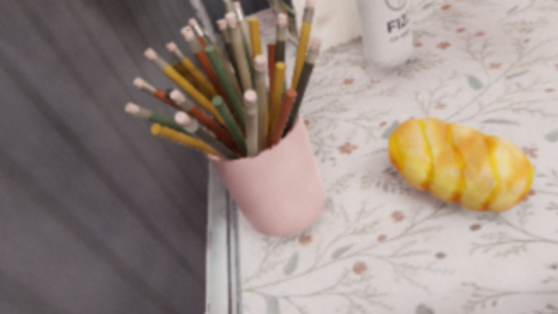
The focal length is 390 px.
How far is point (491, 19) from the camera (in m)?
0.50
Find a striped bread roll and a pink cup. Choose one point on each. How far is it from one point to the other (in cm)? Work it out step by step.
Striped bread roll: at (469, 155), depth ≈ 28.9 cm
Pink cup: at (280, 199), depth ≈ 31.5 cm
Difference across the image ≈ 14.4 cm
Depth difference = 31.5 - 28.9 = 2.6 cm
Total distance = √(difference across the image² + depth difference²) = √(14.4² + 2.6²) = 14.6 cm
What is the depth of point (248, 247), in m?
0.35
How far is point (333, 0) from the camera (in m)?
0.53
